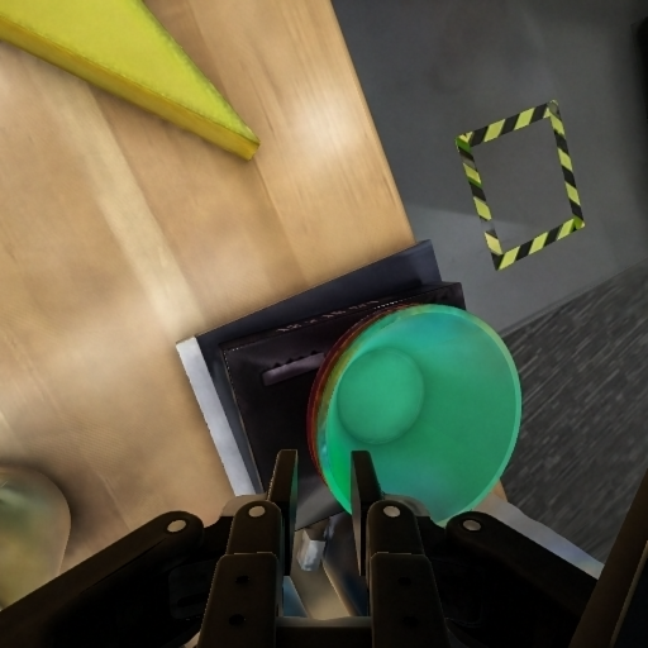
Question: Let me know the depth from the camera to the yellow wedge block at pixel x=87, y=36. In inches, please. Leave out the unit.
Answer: 9.0

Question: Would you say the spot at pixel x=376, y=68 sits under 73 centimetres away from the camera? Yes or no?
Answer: no

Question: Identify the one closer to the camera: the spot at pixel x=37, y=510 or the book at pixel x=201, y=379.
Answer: spot at pixel x=37, y=510

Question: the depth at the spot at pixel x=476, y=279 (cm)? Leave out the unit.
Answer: 160.8

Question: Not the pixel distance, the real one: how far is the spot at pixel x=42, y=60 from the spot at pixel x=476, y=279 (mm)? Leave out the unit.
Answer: 1536

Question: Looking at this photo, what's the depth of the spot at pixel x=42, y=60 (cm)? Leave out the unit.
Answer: 25.4

